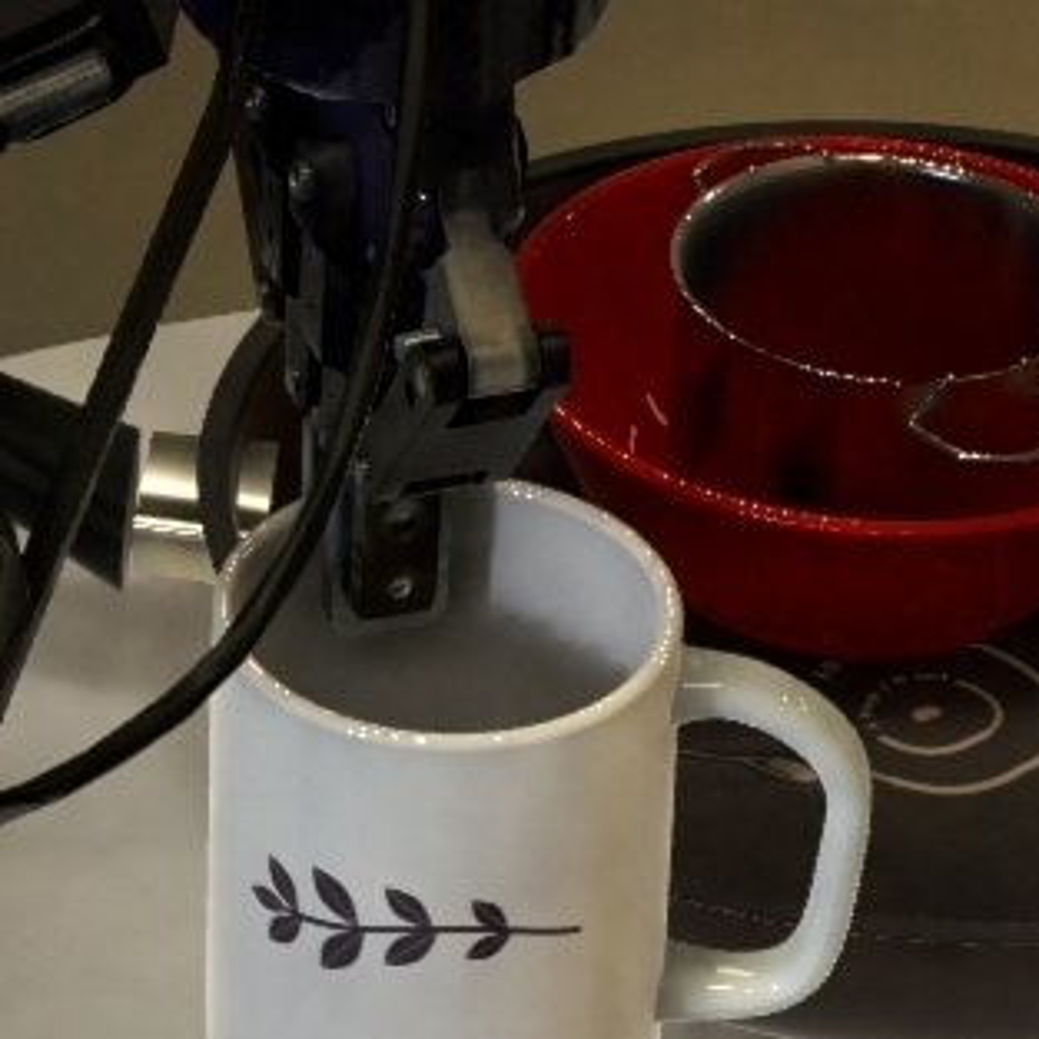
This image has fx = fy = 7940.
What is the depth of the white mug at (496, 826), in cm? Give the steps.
Real span ≈ 11.5 cm
Endpoints: (209, 822), (869, 832)
Span in pixels = √((869 - 209)² + (832 - 822)²) = 660 px
Distance from the camera = focal length × real span / span in pixels = 7940 × 11.5 / 660 = 138.3 cm
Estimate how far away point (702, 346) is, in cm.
171.4
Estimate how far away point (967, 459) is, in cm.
168.6
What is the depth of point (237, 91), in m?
1.254
